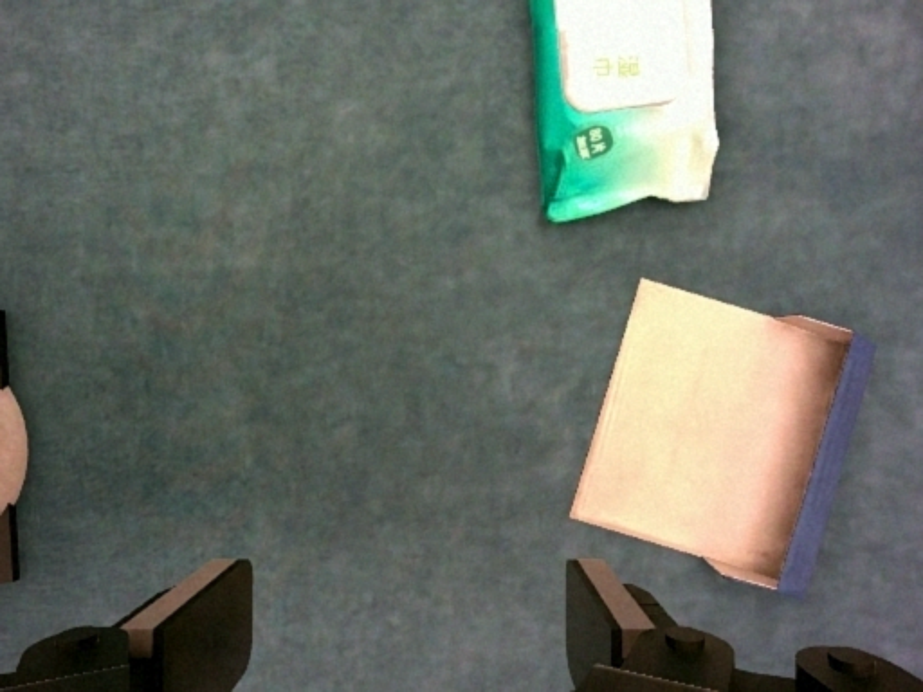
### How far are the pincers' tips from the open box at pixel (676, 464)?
~30.7 cm.

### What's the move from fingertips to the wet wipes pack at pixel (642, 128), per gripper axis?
Right 11.7 cm, then up 18.9 cm, then forward 23.7 cm.

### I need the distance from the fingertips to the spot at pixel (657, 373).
~30.4 cm.

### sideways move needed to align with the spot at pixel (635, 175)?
Right 11.5 cm.

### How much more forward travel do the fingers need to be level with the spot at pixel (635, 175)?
~24.6 cm.

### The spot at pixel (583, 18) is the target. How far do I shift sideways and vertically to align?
Right 8.1 cm, then up 25.1 cm.

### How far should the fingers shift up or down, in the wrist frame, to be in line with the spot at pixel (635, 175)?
Up 16.5 cm.

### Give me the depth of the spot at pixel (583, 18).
~36.3 cm.

